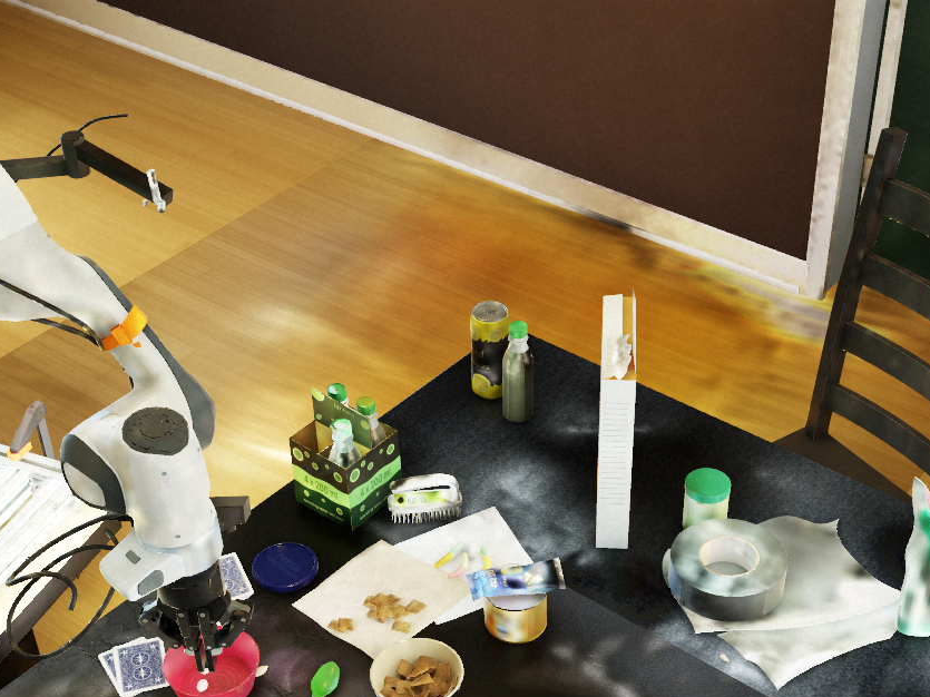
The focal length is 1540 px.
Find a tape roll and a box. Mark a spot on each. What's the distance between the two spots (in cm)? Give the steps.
Tape roll: at (766, 567), depth ≈ 202.2 cm
Box: at (613, 506), depth ≈ 208.0 cm
Difference in the image plane ≈ 21.1 cm
Depth difference = 208.0 - 202.2 = 5.8 cm
Straight-line distance = √(difference in the image plane² + depth difference²) = √(21.1² + 5.8²) = 21.9 cm
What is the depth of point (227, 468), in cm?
343.1
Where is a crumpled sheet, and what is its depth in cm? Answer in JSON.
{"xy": [820, 578], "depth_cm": 207.2}
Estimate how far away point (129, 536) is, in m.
1.68
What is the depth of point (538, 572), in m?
1.98
